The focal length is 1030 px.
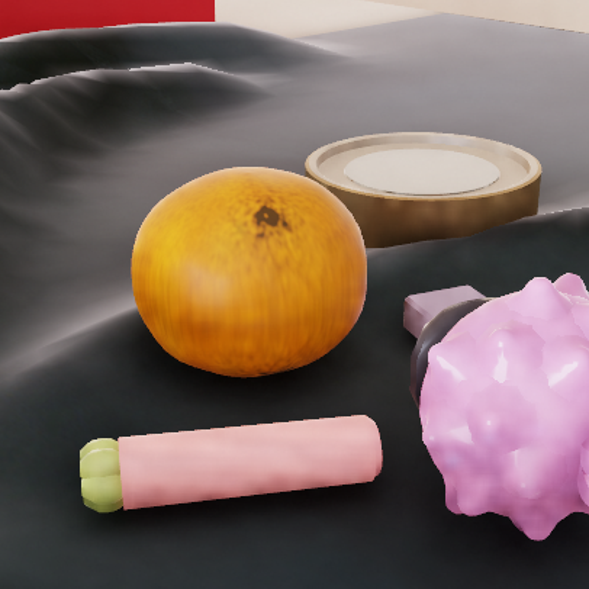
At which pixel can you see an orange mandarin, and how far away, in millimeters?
(247,305), 210 millimeters

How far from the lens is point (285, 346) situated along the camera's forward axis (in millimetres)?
215

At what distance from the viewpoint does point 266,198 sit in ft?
0.711

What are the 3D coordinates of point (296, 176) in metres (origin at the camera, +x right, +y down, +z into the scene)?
(0.000, -0.026, 0.230)

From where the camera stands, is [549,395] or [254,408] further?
[254,408]

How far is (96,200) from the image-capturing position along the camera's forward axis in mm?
353

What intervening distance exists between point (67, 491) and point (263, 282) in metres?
0.056

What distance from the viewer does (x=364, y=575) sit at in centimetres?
17.3

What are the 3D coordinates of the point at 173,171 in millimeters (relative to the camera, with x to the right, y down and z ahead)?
(-45, -46, 385)

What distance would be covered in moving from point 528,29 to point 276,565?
546 mm

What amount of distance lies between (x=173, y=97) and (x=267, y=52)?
0.333ft

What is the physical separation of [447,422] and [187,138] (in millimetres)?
284

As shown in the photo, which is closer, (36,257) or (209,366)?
(209,366)

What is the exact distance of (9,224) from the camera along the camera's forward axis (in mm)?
317

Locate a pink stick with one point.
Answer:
(182, 478)

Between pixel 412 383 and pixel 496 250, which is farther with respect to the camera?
pixel 496 250

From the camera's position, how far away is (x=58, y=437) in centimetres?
20.7

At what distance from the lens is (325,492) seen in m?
0.195

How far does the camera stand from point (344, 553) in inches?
7.00

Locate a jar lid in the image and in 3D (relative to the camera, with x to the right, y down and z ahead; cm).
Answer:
(412, 192), at (3.5, -3.0, 30.4)
